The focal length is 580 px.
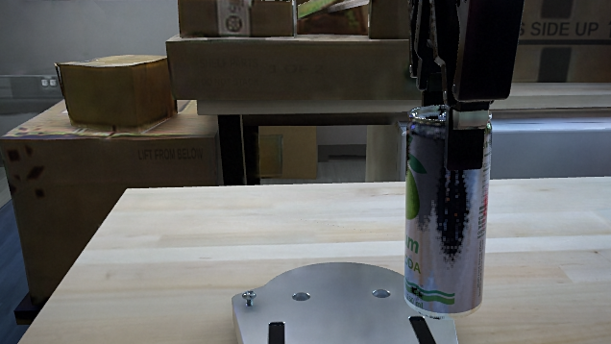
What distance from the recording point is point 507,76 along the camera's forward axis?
0.967 ft

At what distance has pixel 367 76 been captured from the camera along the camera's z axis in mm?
1324

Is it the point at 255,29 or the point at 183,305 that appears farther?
the point at 255,29

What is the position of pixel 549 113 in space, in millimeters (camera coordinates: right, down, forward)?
(610, -146, 1440)

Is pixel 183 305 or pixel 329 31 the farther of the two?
pixel 329 31

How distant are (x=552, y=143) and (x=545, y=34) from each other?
1.013ft

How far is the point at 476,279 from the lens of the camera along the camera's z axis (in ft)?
1.219

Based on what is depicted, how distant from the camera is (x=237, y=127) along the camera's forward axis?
57.55 inches

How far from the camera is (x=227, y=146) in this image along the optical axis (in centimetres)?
147.8

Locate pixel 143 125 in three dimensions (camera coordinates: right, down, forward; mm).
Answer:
(-420, -121, 1522)

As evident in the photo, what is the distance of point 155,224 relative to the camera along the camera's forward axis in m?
0.704

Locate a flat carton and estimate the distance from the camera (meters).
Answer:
[293,68], 1.324 meters

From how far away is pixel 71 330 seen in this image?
50.4 cm

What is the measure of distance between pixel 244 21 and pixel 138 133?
412 millimetres

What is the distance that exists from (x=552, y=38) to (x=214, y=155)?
91.5 centimetres

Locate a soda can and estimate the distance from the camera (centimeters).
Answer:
(433, 258), 36.5 centimeters

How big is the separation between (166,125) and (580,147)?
105.7 centimetres

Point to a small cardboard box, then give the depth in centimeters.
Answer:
[110,100], 150.1 centimeters

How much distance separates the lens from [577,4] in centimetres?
145.0

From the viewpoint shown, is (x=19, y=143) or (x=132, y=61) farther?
(x=132, y=61)
